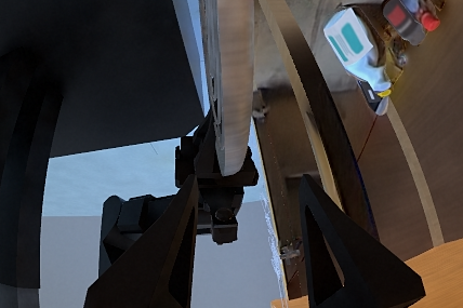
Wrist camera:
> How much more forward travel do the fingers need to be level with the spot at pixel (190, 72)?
Approximately 323 mm.
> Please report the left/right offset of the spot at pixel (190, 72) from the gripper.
Left 83 mm.
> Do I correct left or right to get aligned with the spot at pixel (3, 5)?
Left.
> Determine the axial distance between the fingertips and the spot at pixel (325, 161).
Approximately 82 mm.
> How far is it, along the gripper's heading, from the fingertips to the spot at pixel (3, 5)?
Approximately 213 mm.
